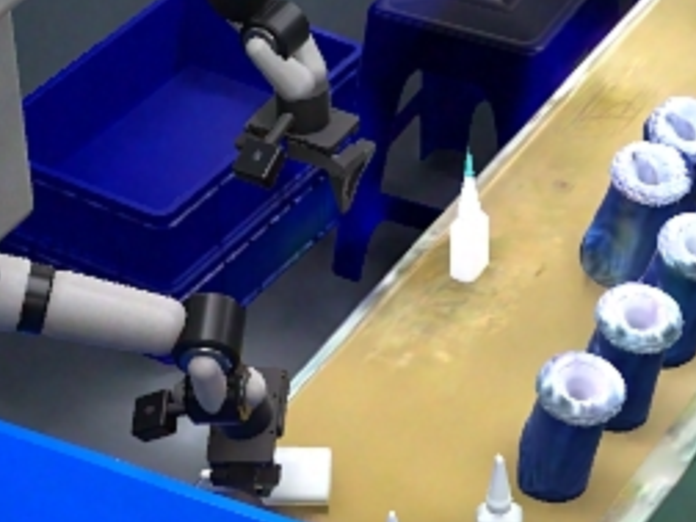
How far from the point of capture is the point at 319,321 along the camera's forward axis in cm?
432.8

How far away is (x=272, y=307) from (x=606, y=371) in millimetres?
1691

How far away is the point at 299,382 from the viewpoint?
2948 millimetres

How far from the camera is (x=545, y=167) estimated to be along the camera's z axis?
3.247 m

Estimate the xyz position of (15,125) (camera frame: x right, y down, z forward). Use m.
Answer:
(-0.350, -0.142, 2.953)

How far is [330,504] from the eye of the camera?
2.799 m

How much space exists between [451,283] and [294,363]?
119.5 centimetres

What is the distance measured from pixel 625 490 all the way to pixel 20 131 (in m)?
0.743

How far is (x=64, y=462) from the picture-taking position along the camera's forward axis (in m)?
2.600

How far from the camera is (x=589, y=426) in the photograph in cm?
269.4

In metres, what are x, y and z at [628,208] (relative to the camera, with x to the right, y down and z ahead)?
(0.299, -0.056, 2.973)

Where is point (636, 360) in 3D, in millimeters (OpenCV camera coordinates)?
(288, 99, 2779)

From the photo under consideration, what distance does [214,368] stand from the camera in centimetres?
251.9

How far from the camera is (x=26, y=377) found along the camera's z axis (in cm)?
424.3

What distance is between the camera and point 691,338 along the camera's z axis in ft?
9.593
